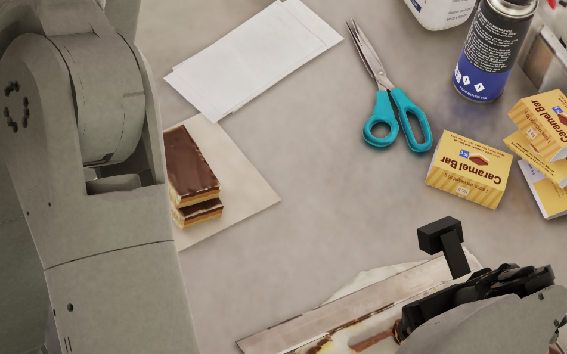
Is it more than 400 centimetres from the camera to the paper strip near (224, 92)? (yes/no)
no
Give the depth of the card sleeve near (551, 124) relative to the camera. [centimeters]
217 centimetres
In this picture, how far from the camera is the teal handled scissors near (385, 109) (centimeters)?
224 centimetres
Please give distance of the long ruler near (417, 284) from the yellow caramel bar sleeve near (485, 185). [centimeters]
17 centimetres
